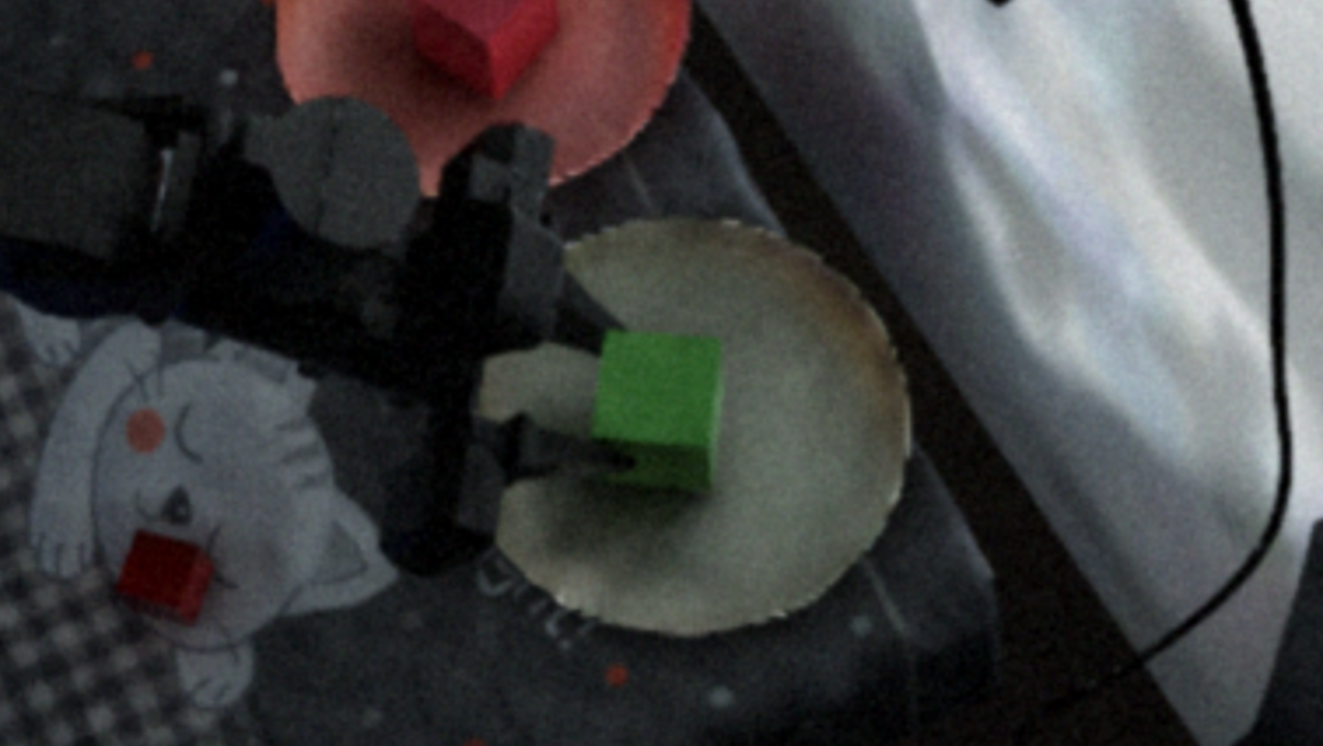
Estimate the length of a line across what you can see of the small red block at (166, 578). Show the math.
Real span ≈ 3.8 cm
Opposite edges: (122, 563), (205, 591)
Span in pixels = √((205 - 122)² + (591 - 563)²) = 88 px
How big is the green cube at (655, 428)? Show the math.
Real span ≈ 6.8 cm
Opposite edges: (650, 486), (664, 333)
Span in pixels = √((664 - 650)² + (486 - 333)²) = 154 px
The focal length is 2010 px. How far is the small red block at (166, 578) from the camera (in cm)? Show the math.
Depth = focal length × real span / span in pixels = 2010 × 3.8 / 88 = 86.8 cm
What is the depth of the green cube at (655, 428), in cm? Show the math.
Depth = focal length × real span / span in pixels = 2010 × 6.8 / 154 = 88.8 cm
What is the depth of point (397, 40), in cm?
97.5
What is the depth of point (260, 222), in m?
0.71
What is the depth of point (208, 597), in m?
0.90
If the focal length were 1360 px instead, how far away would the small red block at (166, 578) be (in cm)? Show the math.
Depth = focal length × real span / span in pixels = 1360 × 3.8 / 88 = 58.7 cm
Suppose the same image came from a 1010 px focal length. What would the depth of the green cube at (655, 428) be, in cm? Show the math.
Depth = focal length × real span / span in pixels = 1010 × 6.8 / 154 = 44.6 cm
